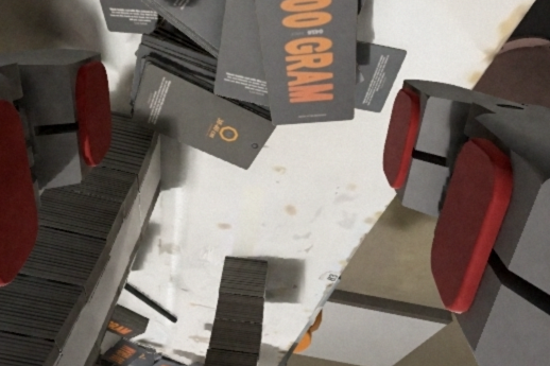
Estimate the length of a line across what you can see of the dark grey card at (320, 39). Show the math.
True span ≈ 4.9 cm
Endpoints: (261, 46), (356, 35)
Apparent span = √((356 − 261)² + (46 − 35)²) = 96 px
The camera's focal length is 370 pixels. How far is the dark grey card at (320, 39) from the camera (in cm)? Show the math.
Depth = focal length × true span ÷ apparent span = 370 × 4.9 ÷ 96 = 18.9 cm
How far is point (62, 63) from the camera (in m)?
0.101
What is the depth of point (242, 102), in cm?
24.8
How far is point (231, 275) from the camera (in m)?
0.422
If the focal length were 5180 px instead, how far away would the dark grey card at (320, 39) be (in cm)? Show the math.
Depth = focal length × true span ÷ apparent span = 5180 × 4.9 ÷ 96 = 264.4 cm
